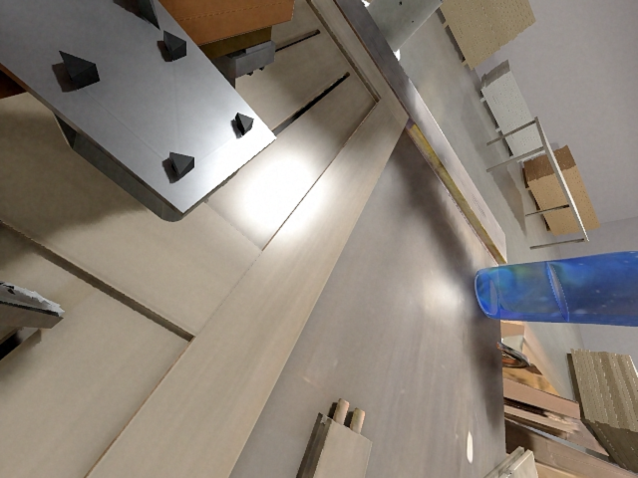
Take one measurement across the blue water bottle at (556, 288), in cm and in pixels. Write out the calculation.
Actual size ~ 9.1 cm
Edges: (556, 260), (556, 322)
Size in pixels = 322 - 260 = 62 px
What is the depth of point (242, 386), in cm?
12.1
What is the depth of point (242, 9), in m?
0.062
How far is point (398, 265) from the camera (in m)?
0.265
